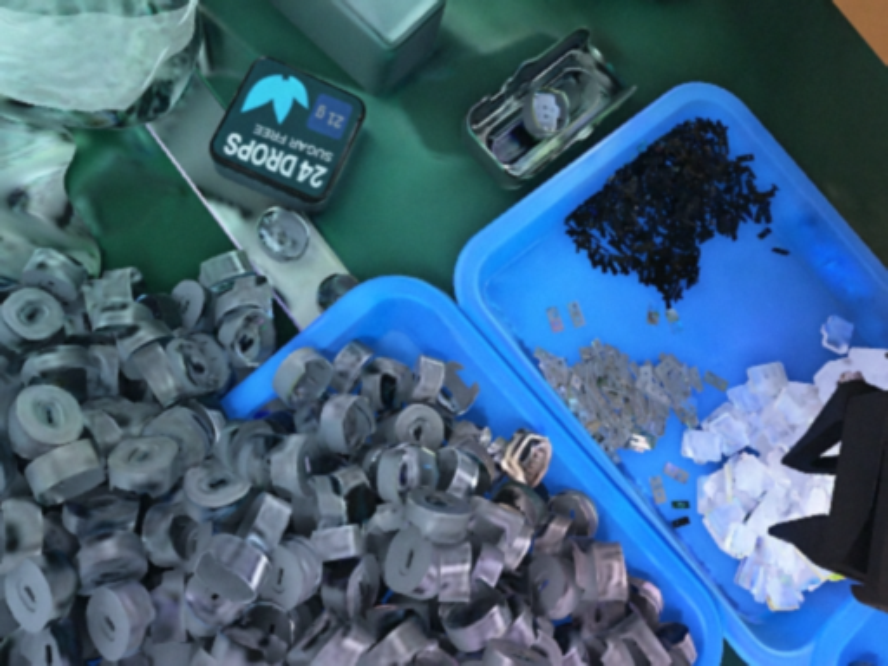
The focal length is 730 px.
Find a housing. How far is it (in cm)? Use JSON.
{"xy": [233, 554], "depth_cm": 28.4}
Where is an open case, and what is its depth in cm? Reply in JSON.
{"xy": [600, 91], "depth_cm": 44.8}
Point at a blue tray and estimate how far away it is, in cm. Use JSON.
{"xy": [510, 264], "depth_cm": 41.9}
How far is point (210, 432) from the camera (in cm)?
32.4
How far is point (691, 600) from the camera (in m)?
0.363
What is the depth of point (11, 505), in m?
0.274
